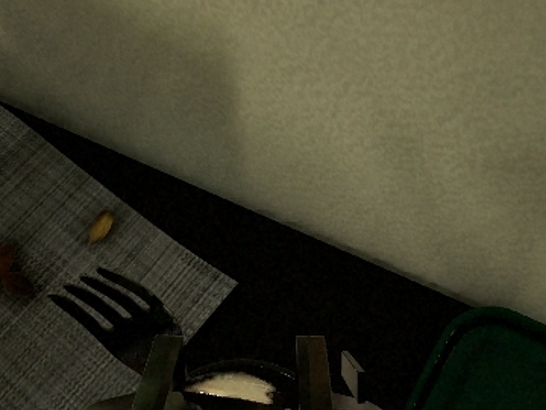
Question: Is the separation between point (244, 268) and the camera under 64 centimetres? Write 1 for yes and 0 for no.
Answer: 1

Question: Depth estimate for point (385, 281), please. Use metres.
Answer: It's roughly 0.397 metres from the lens.

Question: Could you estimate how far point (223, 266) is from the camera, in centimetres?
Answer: The depth is 40.8 centimetres.

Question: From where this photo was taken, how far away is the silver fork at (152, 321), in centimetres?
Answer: Somewhere near 25.0 centimetres.

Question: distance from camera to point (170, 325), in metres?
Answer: That's 0.253 metres.

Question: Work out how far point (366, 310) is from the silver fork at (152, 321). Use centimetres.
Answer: That's roughly 16.3 centimetres.

